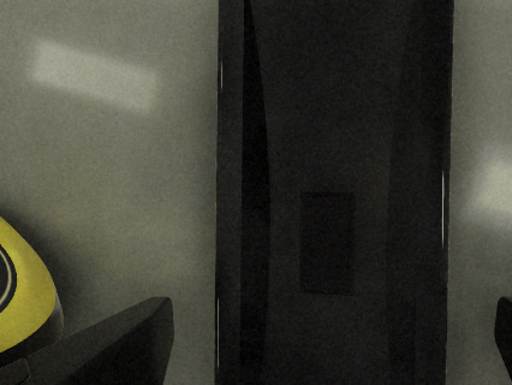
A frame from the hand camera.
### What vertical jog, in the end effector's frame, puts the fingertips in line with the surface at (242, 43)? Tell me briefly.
Looks like 2.3 inches up.

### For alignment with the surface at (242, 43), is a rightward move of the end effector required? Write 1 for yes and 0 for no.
0

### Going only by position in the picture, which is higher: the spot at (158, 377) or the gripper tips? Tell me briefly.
The gripper tips are higher in the picture.

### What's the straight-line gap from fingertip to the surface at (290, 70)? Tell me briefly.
About 2.1 inches from the surface at (290, 70).

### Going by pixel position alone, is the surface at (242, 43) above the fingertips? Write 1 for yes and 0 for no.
1.

